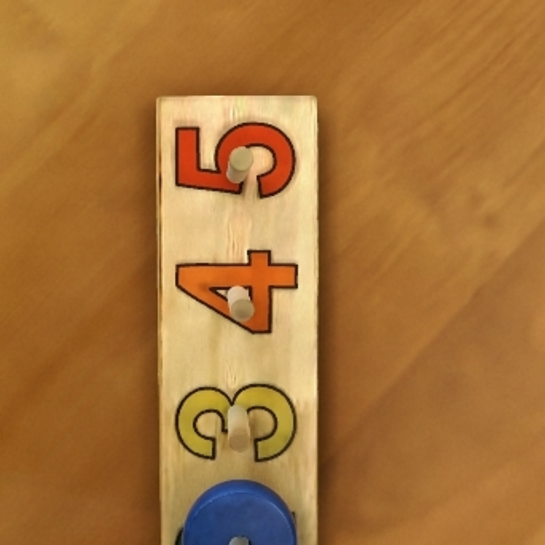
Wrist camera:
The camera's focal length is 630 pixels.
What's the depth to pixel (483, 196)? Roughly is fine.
23cm
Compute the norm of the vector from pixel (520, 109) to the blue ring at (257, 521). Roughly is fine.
17cm
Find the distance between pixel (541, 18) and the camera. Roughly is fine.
22cm
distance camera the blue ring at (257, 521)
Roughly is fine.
21cm
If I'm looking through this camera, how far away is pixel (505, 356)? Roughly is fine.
23cm
